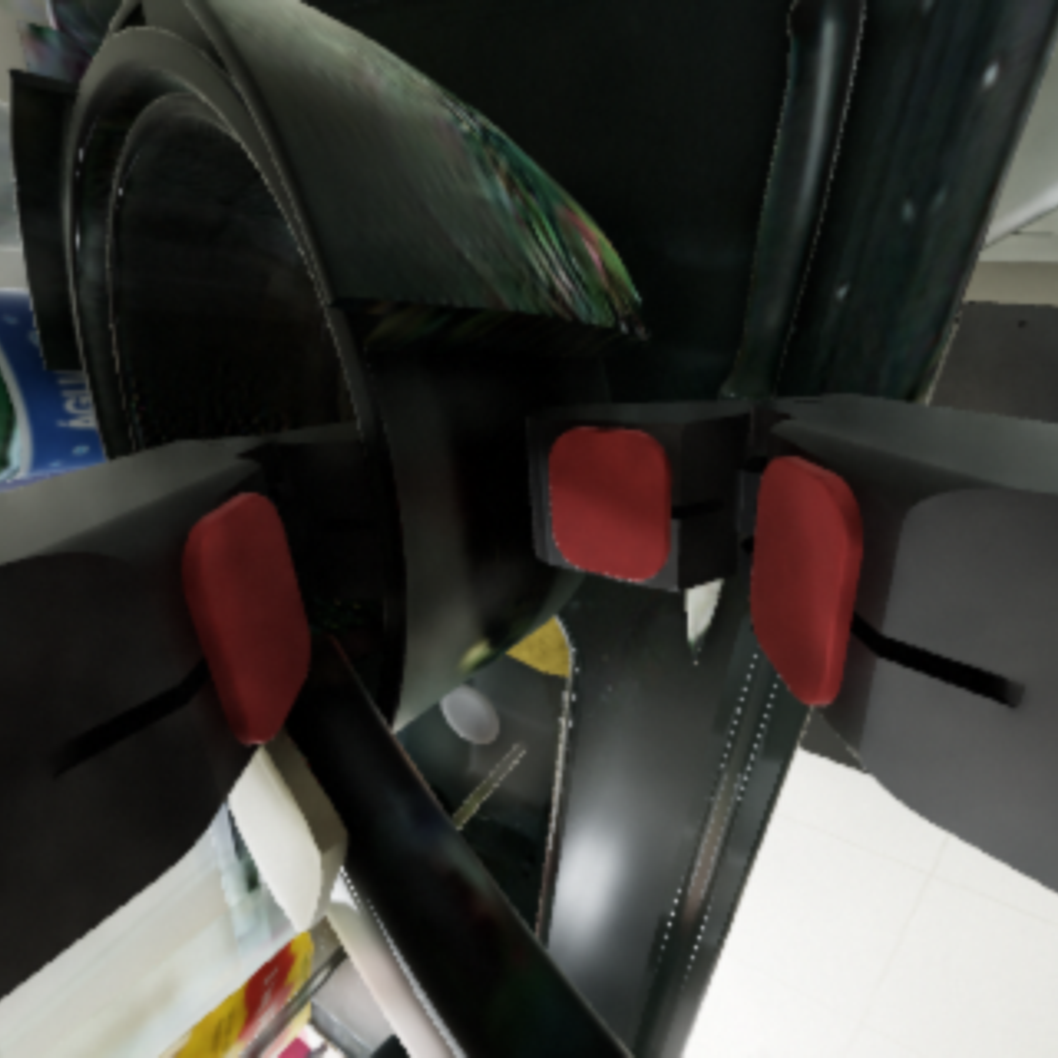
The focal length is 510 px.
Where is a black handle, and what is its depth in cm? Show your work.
Pixel: (798, 229)
Edges: (764, 195), (826, 206)
Apparent size = √((826 - 764)² + (206 - 195)²) = 63 px
Actual size ≈ 2.1 cm
Distance = focal length · actual size / apparent size = 510 · 2.1 / 63 = 17.0 cm
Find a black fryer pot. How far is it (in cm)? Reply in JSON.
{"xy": [444, 292], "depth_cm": 9.1}
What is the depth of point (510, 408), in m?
0.135
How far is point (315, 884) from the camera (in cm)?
8.9
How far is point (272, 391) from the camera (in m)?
0.267
